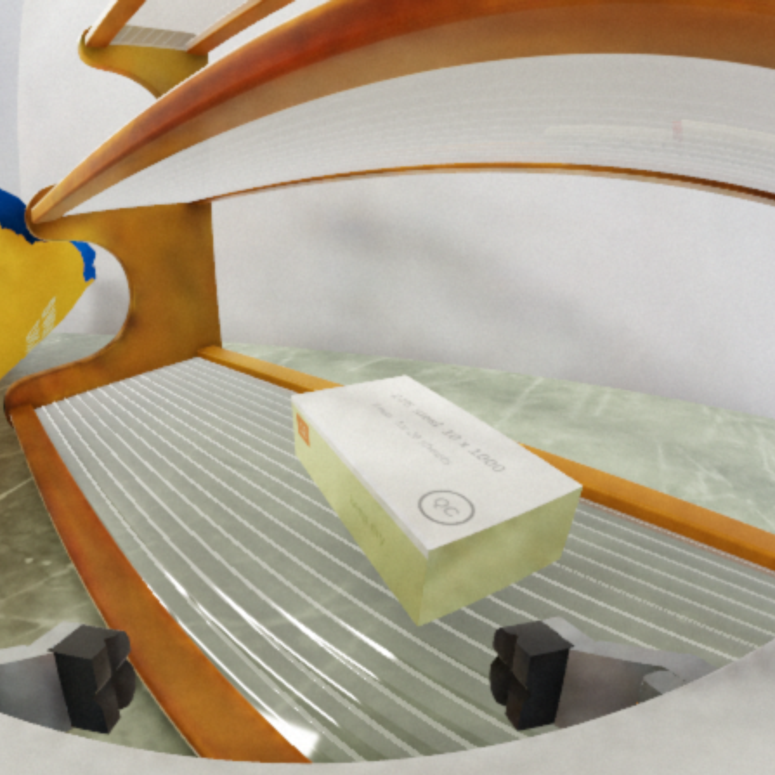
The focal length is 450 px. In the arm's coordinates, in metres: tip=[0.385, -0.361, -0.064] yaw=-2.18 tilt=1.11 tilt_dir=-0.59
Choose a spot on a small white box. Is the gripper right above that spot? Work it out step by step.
Small white box: at (422, 512)
Going straight down, the gripper lands at: (315, 712)
Offset right in the picture: about 0.029 m
Offset up in the picture: about 0.040 m
Picture right, in the arm's axes = (cos(yaw), sin(yaw)) = (cos(-2.18), sin(-2.18)) = (-0.572, -0.820)
Picture up, in the arm's axes = (-sin(yaw), cos(yaw)) = (0.820, -0.572)
Move = offset right * picture right + offset up * picture up = 0.029 * (-0.572, -0.820) + 0.040 * (0.820, -0.572) = (0.016, -0.047) m
Goal = tip + move = (0.385, -0.361) + (0.016, -0.047) = (0.401, -0.408) m
Distance to move = sqrt(0.016^2 + (-0.047)^2) = 0.050 m
Lined up (within 0.02 m)? 0.050 >= 0.02, so no
